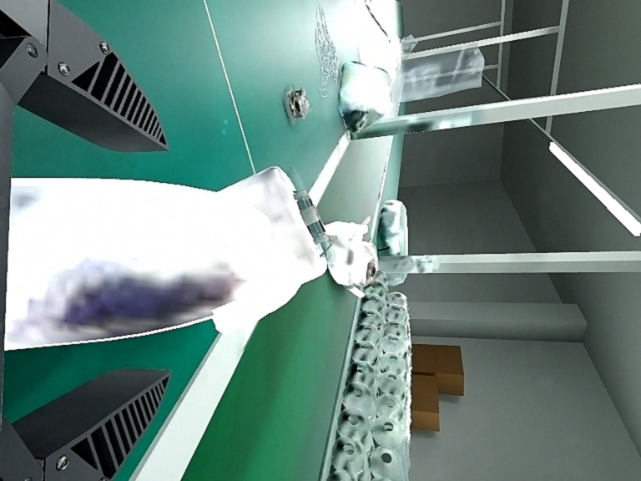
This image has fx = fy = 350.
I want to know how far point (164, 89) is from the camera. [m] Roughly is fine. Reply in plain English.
Point (164, 89) sits about 0.29 meters away.

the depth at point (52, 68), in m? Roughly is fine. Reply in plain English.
0.10 meters, roughly.

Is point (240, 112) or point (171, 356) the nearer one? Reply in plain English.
Point (171, 356) is the nearer one.

